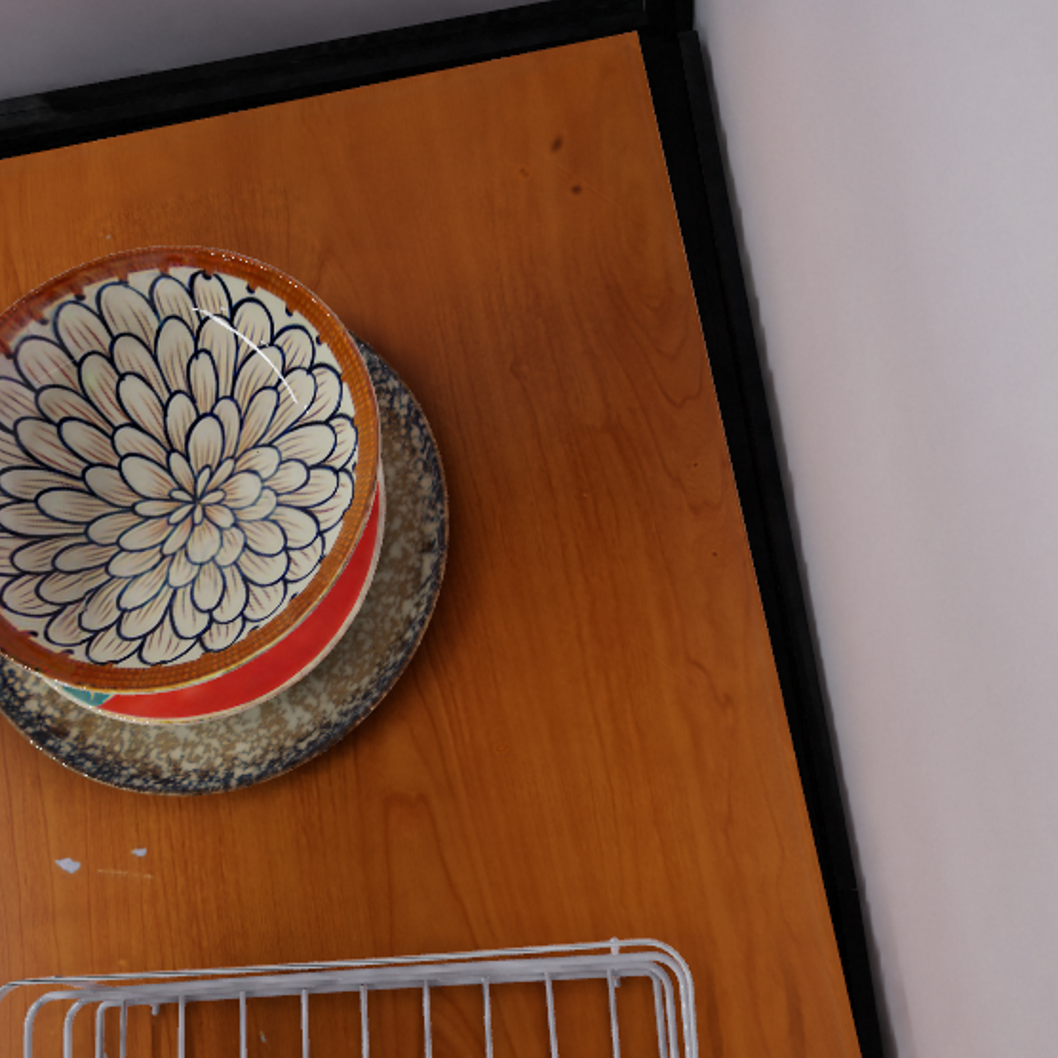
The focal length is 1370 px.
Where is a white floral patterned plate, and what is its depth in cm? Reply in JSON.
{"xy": [107, 533], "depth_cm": 62.0}
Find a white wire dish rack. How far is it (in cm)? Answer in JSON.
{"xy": [581, 963], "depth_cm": 60.2}
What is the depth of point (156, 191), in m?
0.81
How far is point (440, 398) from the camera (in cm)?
76.4
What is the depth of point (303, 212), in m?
0.80
